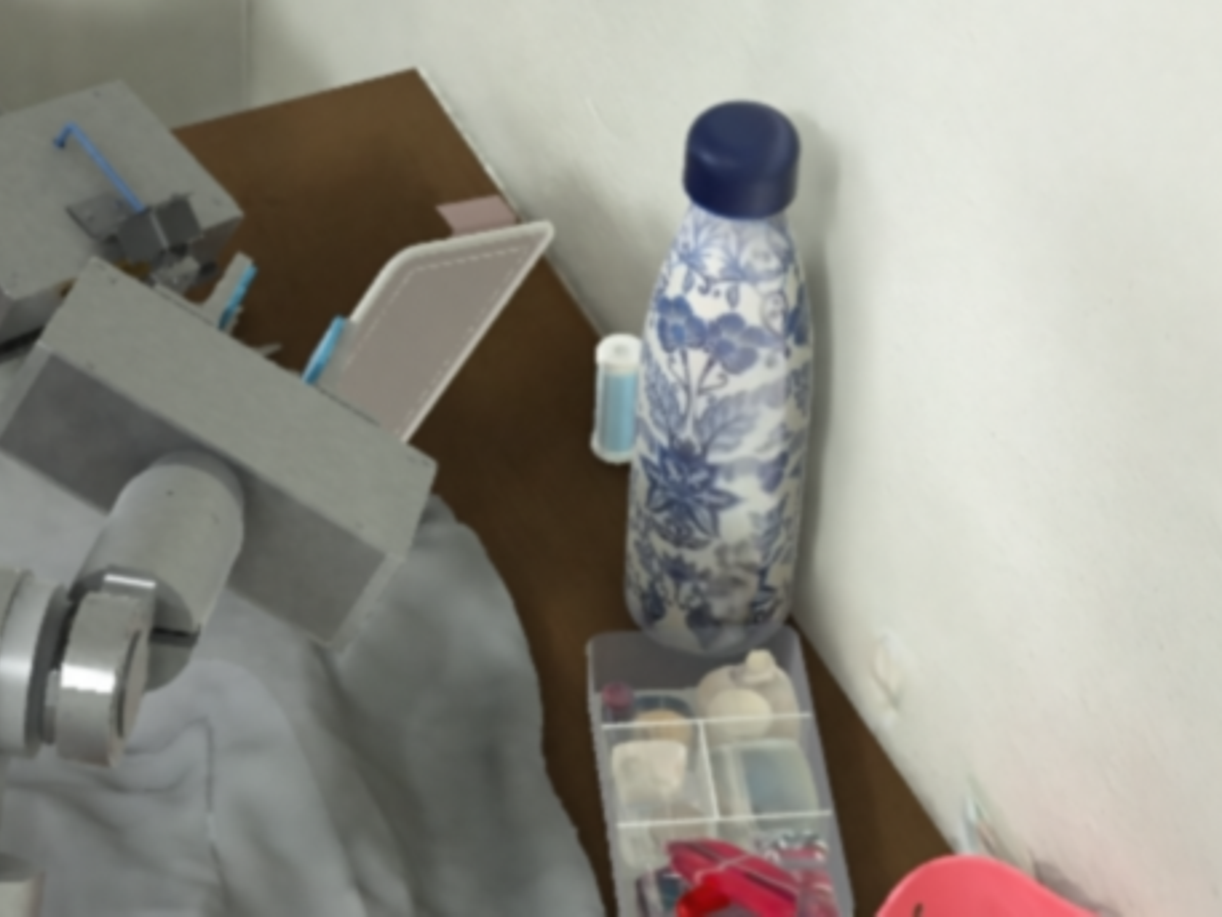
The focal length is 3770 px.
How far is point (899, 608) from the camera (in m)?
1.59
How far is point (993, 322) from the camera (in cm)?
145.6
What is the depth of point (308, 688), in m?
1.56
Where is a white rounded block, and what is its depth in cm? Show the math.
Position in the image: (664, 760)
Endpoints: (613, 771), (683, 771)
Size in pixels = 683 − 613 = 70 px
True size ≈ 2.9 cm
Distance = focal length × true size / size in pixels = 3770 × 2.9 / 70 = 156.2 cm
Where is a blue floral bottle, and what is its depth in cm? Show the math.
Position in the image: (744, 415)
Endpoints: (633, 413), (807, 426)
Size in pixels = √((807 − 633)² + (426 − 413)²) = 174 px
True size ≈ 7.4 cm
Distance = focal length × true size / size in pixels = 3770 × 7.4 / 174 = 160.3 cm
